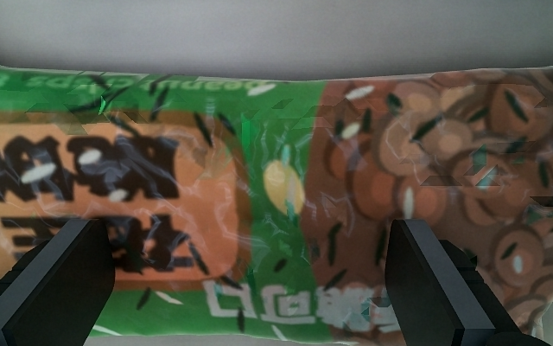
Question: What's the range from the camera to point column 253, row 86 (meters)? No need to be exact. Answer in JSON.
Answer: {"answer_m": 0.10}

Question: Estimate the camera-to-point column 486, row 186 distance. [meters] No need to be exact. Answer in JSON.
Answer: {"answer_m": 0.10}

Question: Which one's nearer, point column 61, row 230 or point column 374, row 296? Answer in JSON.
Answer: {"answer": "point column 61, row 230"}

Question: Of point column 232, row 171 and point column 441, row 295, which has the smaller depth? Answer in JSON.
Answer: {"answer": "point column 441, row 295"}

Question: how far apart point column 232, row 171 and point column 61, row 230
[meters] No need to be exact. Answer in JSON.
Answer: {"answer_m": 0.04}

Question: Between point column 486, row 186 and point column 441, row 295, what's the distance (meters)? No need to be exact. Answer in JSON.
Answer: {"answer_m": 0.04}

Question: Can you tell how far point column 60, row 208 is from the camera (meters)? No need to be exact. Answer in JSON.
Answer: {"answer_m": 0.10}

